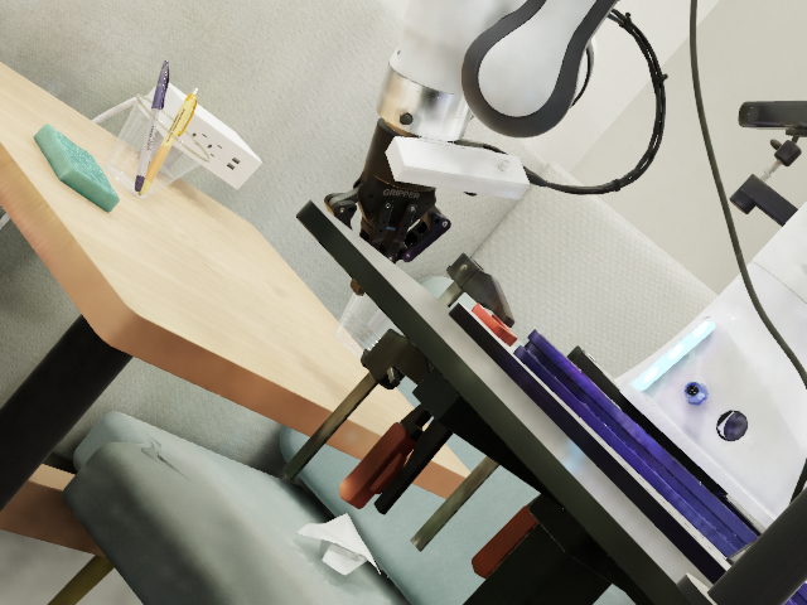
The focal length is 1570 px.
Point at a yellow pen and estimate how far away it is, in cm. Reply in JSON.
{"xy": [182, 120], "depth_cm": 158.7}
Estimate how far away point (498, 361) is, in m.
1.180
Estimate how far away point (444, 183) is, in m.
1.403
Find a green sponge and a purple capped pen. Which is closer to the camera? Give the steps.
Green sponge: at (75, 174), depth ≈ 134.5 cm
Purple capped pen: at (162, 92), depth ≈ 157.7 cm
Compare the depths: 134.5 < 157.7
Closer to the camera: green sponge
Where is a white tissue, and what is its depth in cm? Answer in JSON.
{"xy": [342, 540], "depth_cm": 221.2}
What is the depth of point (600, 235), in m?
2.408
